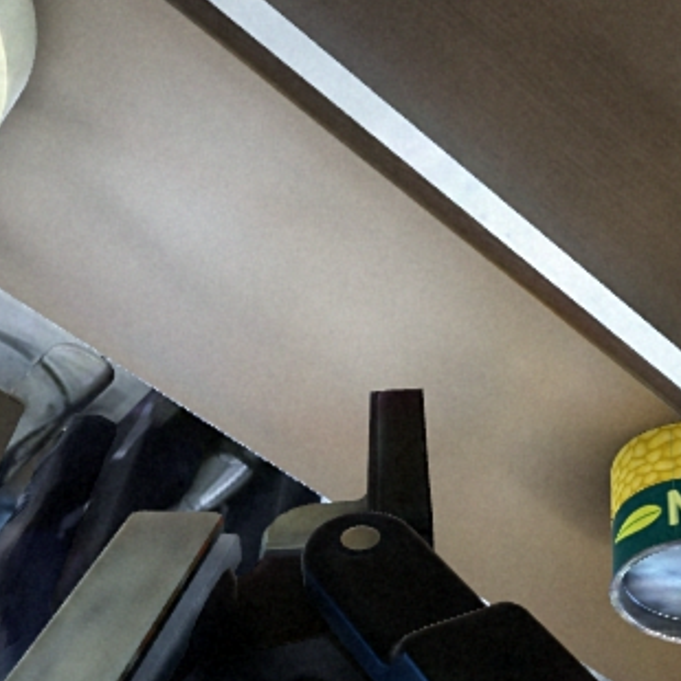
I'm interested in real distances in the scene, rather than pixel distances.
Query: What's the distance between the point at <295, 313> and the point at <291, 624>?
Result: 31.5 centimeters
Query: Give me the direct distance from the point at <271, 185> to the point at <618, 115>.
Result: 18.4 centimeters
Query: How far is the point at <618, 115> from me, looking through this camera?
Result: 49.6 centimeters
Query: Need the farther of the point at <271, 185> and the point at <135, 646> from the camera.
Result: the point at <271, 185>
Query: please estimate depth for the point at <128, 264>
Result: 42.5 centimeters
